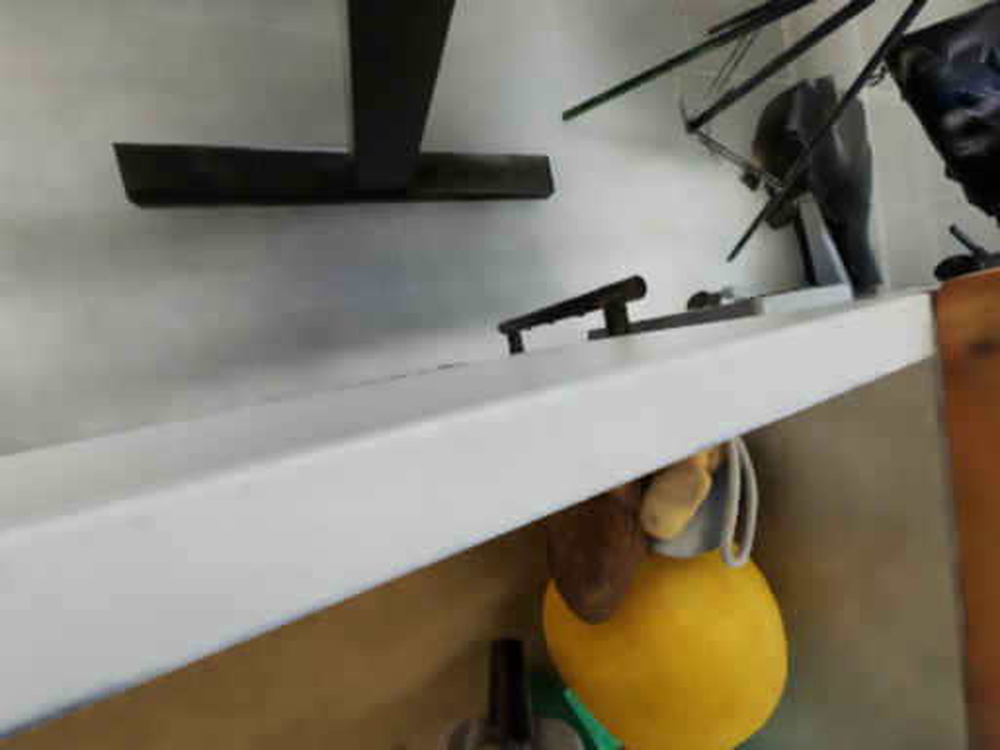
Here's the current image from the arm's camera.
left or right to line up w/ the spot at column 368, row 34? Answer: I'm going with left.
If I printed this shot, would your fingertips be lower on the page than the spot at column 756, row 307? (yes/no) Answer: Yes.
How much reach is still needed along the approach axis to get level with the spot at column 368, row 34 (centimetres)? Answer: Something like 15.2 centimetres.
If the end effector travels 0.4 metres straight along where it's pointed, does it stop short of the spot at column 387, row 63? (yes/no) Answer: No.
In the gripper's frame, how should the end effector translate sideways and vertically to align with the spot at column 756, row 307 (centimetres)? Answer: Move 15.1 centimetres to the right and 14.2 centimetres up.
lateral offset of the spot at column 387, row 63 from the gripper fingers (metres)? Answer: About 0.107 metres to the left.
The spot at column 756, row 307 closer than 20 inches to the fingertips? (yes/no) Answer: Yes.
